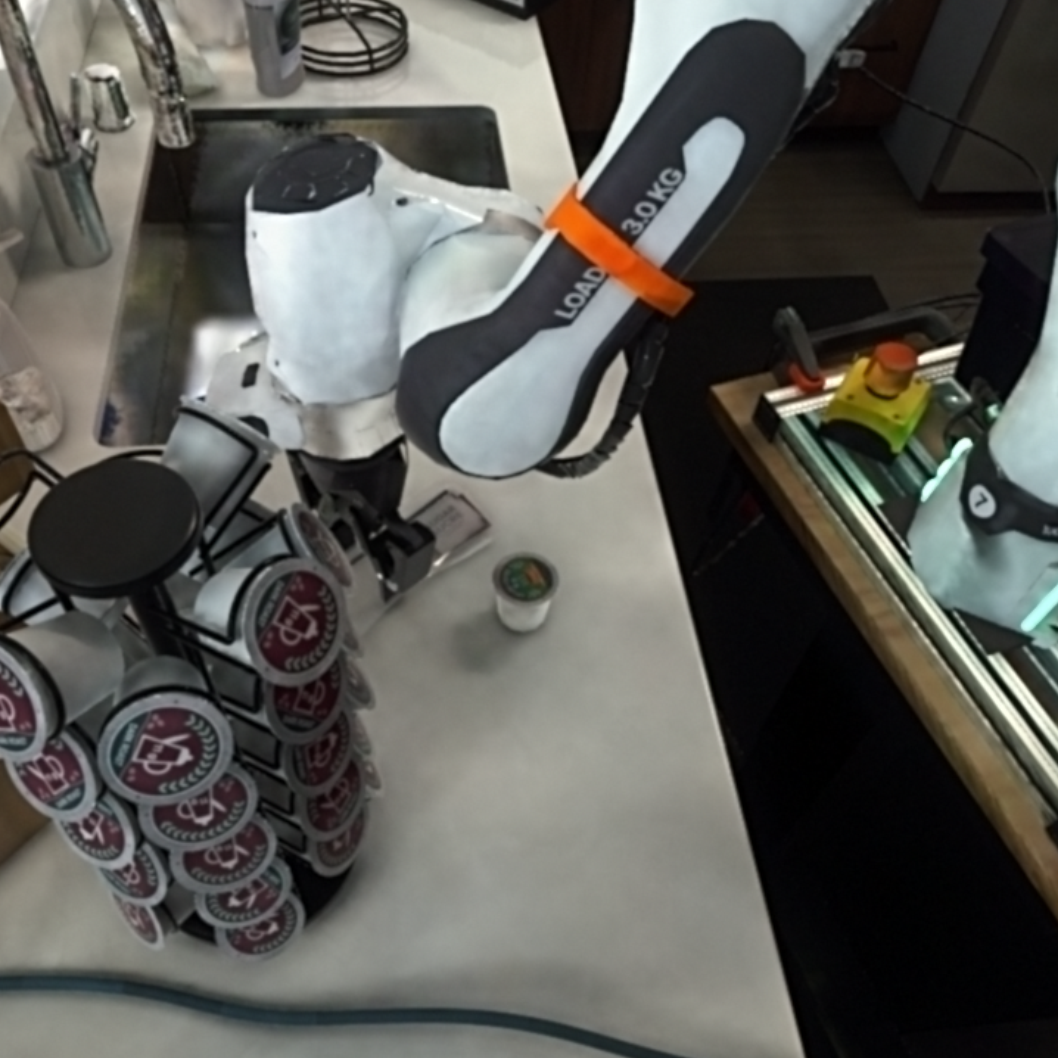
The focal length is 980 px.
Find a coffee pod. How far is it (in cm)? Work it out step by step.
Pixel: (187, 753)
Edge pixels: (97, 749), (232, 749)
Span in the image = 232 - 97 = 135 px
True span ≈ 5.0 cm
Depth = focal length * true span / span in the image = 980 * 5.0 / 135 = 36.3 cm
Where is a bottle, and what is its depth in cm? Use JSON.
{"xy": [265, 27], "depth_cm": 113.6}
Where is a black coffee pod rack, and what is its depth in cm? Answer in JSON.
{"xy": [78, 532], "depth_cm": 38.2}
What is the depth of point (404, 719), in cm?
71.5
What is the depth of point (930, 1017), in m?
1.413
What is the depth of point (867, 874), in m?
1.534
